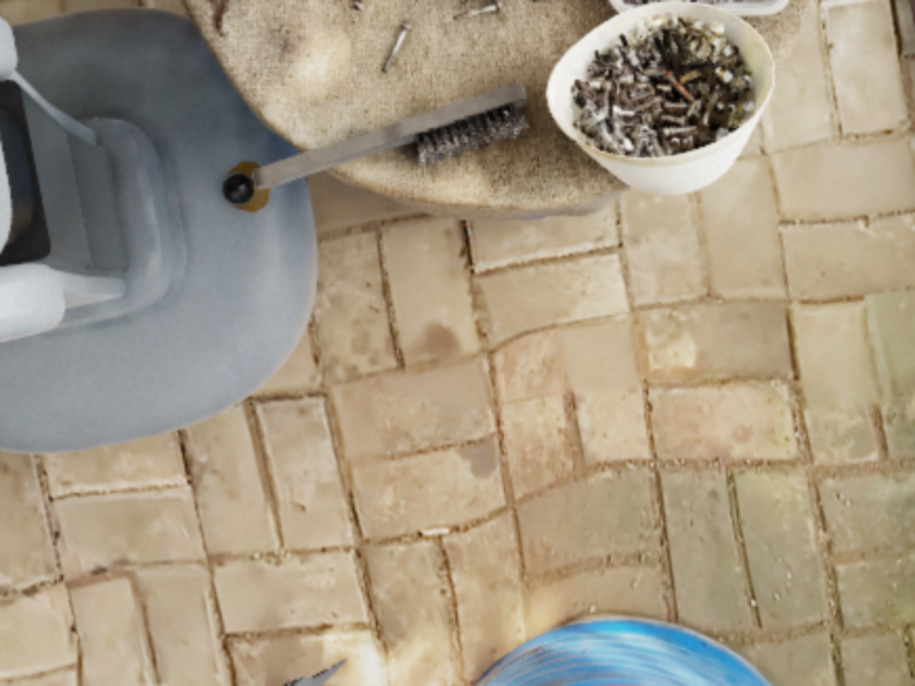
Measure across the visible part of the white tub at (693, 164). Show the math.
Physical span ≈ 15.9 cm
Edge pixels: (603, 165), (725, 12)
Apparent span = √((725 − 603)² + (165 − 12)²) = 196 px
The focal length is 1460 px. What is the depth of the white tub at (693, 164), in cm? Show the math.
Depth = focal length × physical span ÷ apparent span = 1460 × 15.9 ÷ 196 = 118.4 cm
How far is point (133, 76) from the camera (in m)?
1.853
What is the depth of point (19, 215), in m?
1.182
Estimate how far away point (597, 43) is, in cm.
117.2
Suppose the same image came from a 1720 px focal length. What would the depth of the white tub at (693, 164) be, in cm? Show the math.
Depth = focal length × physical span ÷ apparent span = 1720 × 15.9 ÷ 196 = 139.5 cm
